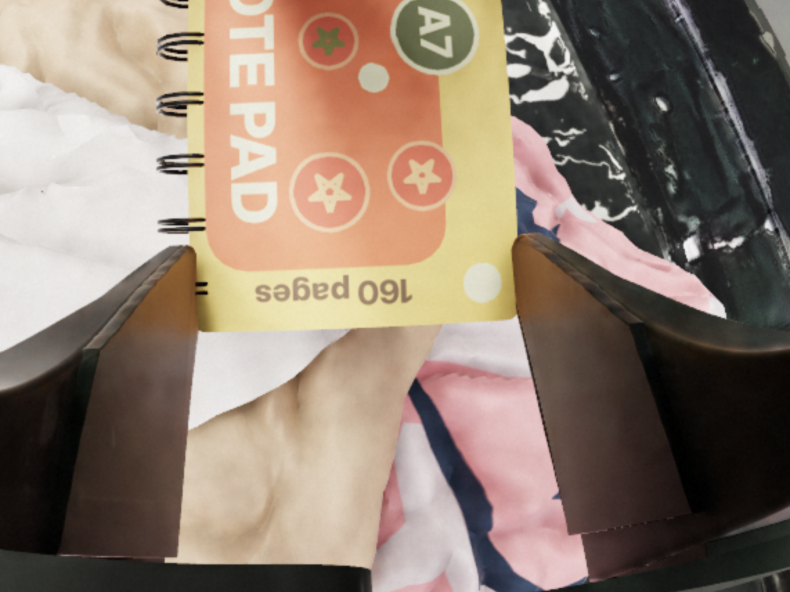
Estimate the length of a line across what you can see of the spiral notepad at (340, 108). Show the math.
Real span ≈ 8.4 cm
Endpoints: (164, 115), (510, 102)
Apparent span = √((510 − 164)² + (115 − 102)²) = 346 px
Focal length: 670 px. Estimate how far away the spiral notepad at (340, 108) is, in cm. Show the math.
Distance from the camera = focal length × real span ÷ apparent span = 670 × 8.4 ÷ 346 = 16.3 cm
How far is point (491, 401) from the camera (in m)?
0.243
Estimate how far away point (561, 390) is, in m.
0.124
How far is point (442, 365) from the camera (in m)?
0.257
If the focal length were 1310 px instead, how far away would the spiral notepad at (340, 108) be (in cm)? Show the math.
Distance from the camera = focal length × real span ÷ apparent span = 1310 × 8.4 ÷ 346 = 31.8 cm
